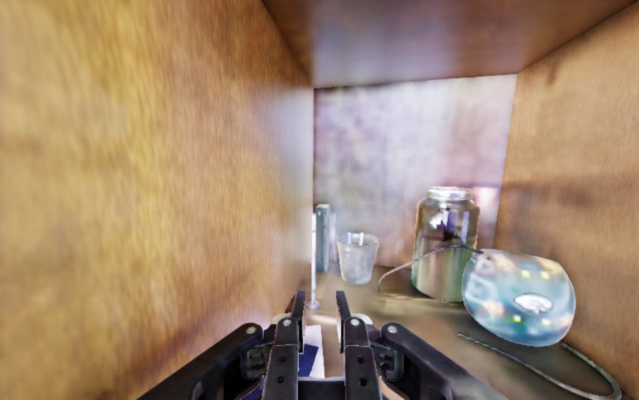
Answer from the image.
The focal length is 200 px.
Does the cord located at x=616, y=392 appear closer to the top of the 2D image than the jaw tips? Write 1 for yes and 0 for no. 0.
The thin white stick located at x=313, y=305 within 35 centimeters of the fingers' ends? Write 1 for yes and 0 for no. 1
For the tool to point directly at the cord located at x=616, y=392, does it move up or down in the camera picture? Down.
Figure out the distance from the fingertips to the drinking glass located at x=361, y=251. 18.2 centimeters.
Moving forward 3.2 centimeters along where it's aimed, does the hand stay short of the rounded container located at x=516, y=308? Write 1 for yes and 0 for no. 1
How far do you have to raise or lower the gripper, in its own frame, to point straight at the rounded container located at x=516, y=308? Down: 3.9 centimeters.
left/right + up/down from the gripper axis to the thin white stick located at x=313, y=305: Left: 1.0 centimeters, down: 7.7 centimeters.
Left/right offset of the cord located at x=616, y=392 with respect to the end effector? Right: 25.9 centimeters.
